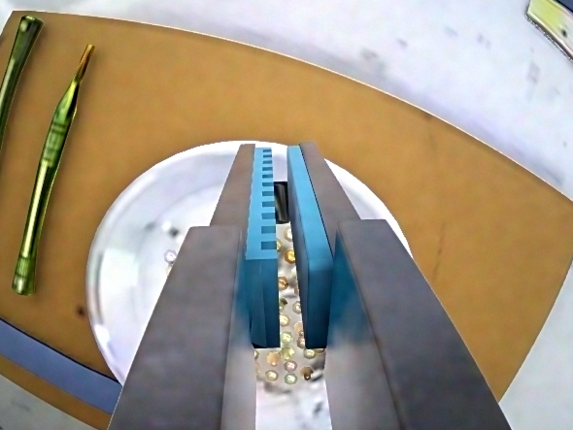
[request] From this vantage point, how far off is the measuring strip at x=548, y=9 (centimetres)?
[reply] 13.1 centimetres
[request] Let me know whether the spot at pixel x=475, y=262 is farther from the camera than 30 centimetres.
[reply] nope
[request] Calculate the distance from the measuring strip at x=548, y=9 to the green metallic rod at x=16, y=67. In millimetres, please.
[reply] 248 millimetres
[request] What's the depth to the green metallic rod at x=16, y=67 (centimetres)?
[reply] 10.3 centimetres
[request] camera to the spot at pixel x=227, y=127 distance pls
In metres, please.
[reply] 0.118 metres
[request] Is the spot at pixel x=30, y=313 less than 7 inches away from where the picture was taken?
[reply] yep
